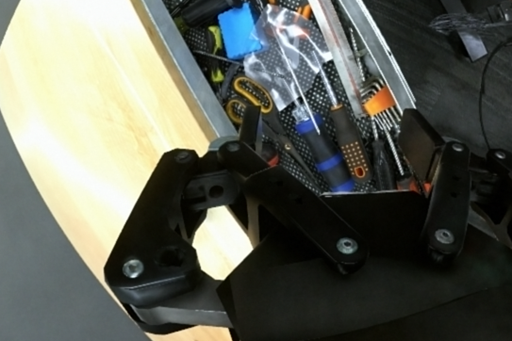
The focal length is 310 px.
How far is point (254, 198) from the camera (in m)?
0.09
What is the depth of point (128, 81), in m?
0.32
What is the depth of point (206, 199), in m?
0.11
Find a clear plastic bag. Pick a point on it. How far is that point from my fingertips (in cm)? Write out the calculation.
Where the fingertips would meet: at (330, 118), depth ≈ 16.4 cm
Clear plastic bag: at (303, 48), depth ≈ 35.6 cm
Ahead = object depth − fingertip depth = 35.6 − 16.4 = 19.2 cm
Right of the fingertips ≈ -0.9 cm
Down from the fingertips ≈ -9.4 cm
Total distance = √(ahead² + right² + down²) = √(19.2² + (-0.9)² + (-9.4)²) = 21.4 cm
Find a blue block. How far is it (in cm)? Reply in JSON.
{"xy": [239, 43], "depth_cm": 36.3}
